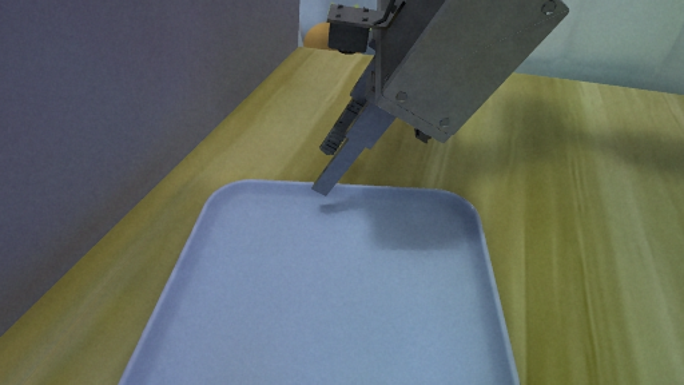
Find the depth of point (306,384). Tell me briefly. Answer: Looks like 0.225 m.
Give the 3D distance separating point (241,298) and point (381,32). Tell me briefly. Answer: 0.190 m or so.
Now determine: point (378,8) or point (381,32), which is farther from the camera? Answer in a sentence. Answer: Point (378,8) lies farther out.
Is the distance from the camera to point (378,270) greater than the distance to point (545,8)? Return a boolean. Answer: True
How far is point (287,281) away from point (378,270)? Answer in a sentence. Answer: I'd say 0.063 m.
I'm wondering how far point (545,8) is from point (306,384). Answer in a sentence. Answer: I get 0.214 m.
depth from camera for point (241,298)
Answer in a sentence. Answer: That's 0.266 m.
